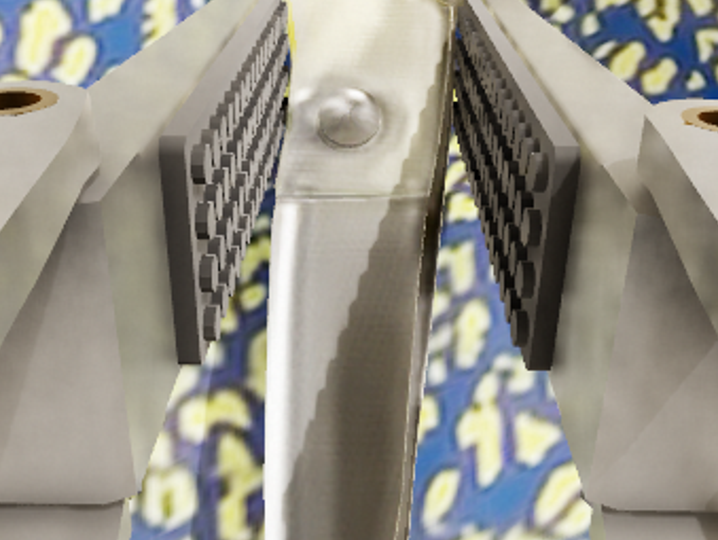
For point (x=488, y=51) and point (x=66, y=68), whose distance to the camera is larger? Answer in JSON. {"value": "point (x=66, y=68)"}
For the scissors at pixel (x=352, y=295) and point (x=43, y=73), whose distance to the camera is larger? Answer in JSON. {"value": "point (x=43, y=73)"}
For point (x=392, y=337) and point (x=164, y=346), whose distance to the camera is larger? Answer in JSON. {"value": "point (x=392, y=337)"}
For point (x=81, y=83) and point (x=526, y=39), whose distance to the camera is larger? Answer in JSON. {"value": "point (x=81, y=83)"}
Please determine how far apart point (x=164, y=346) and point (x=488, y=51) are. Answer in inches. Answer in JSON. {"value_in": 2.2}
